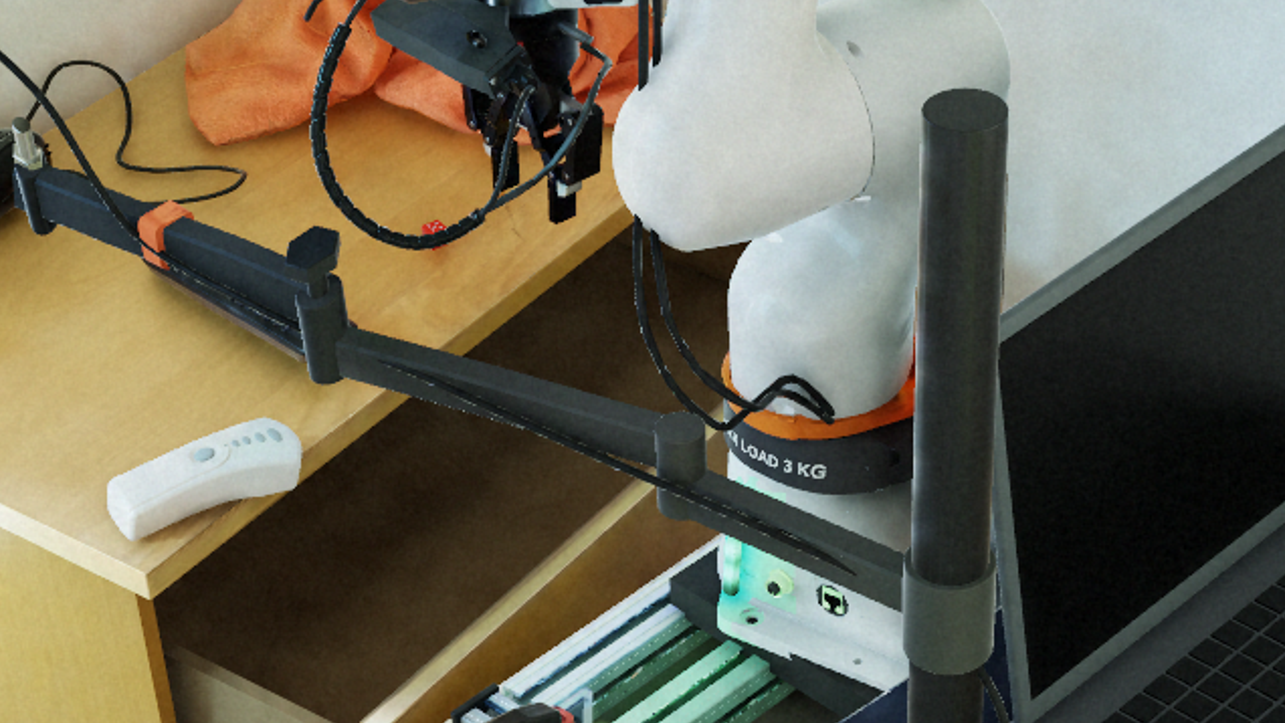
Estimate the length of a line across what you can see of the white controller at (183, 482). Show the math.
Actual span ≈ 13.9 cm
Edges: (107, 508), (300, 445)
Apparent span = √((300 - 107)² + (508 - 445)²) = 203 px
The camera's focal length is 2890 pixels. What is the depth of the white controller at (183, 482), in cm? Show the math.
Distance = focal length × actual span / apparent span = 2890 × 13.9 / 203 = 197.9 cm
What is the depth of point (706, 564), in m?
1.865
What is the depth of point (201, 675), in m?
2.032
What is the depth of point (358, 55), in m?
2.374
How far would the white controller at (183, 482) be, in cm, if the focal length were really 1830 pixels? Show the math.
Distance = focal length × actual span / apparent span = 1830 × 13.9 / 203 = 125.3 cm
